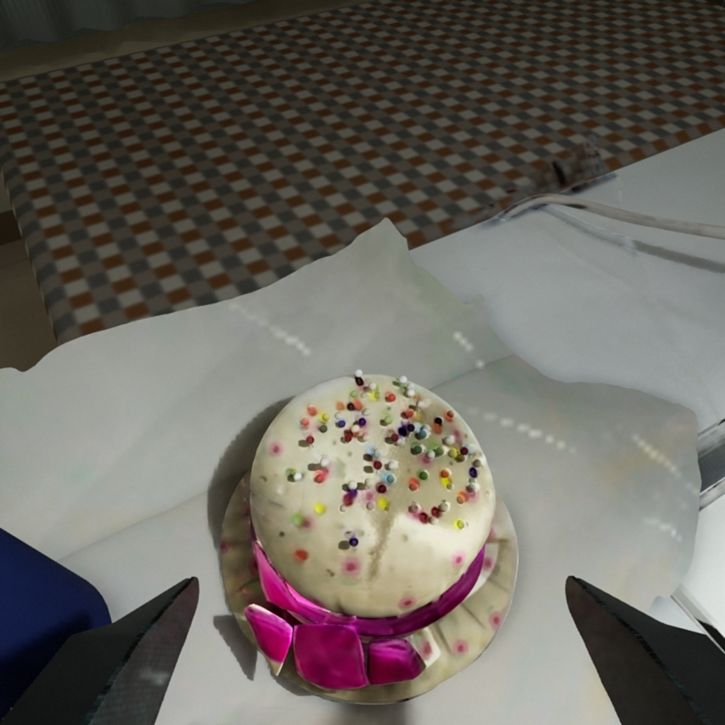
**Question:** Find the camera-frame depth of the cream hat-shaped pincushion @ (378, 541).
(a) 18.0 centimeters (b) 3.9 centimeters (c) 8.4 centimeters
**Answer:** (a) 18.0 centimeters

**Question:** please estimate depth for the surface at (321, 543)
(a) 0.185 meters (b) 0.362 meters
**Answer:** (a) 0.185 meters

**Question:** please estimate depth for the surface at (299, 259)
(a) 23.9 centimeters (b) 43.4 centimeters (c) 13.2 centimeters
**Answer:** (b) 43.4 centimeters

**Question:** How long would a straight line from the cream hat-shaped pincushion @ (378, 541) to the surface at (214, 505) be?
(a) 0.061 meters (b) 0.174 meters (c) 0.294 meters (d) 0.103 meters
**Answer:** (d) 0.103 meters

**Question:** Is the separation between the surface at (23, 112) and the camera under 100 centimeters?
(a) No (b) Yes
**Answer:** (b) Yes

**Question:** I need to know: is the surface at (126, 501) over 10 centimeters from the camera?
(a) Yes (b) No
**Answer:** (a) Yes

